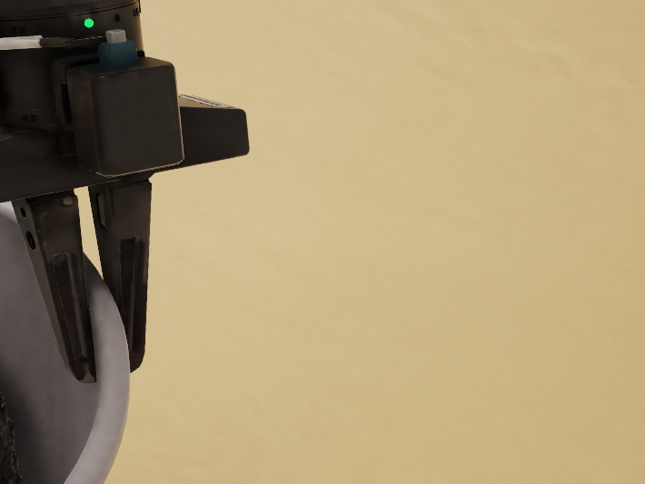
viewer distance to the surface at <262, 275>: 98.2 centimetres
the surface at <540, 288> depth: 98.9 centimetres
camera range to the surface at <155, 261>: 98.4 centimetres
the surface at <484, 321> depth from viewpoint: 96.8 centimetres
distance camera to the surface at <209, 169>: 104.4 centimetres
lens-to-surface at <325, 177> distance: 104.5 centimetres
distance from camera to the surface at <349, 480>: 88.0 centimetres
